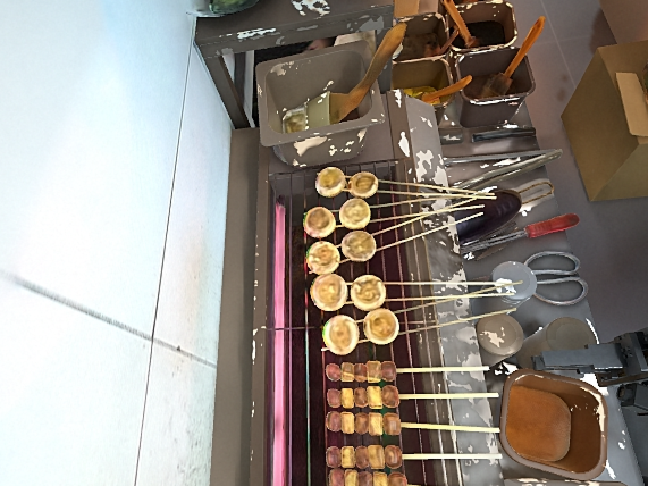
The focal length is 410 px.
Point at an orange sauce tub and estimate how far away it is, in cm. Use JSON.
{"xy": [543, 401], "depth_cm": 62.8}
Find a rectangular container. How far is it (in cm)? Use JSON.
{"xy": [338, 70], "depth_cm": 63.4}
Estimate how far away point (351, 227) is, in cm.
56.3
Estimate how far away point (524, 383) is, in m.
0.62
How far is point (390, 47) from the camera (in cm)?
51.0
